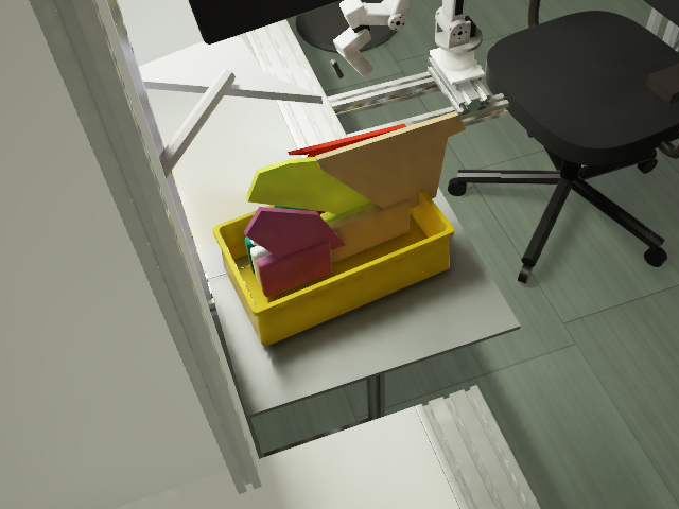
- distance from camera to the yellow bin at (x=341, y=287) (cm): 100
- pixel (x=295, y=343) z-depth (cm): 102
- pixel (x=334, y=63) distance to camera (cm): 120
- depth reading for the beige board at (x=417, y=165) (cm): 103
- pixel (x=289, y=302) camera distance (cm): 97
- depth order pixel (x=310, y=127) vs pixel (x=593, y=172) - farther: pixel (x=593, y=172)
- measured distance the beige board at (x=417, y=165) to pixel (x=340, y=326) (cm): 25
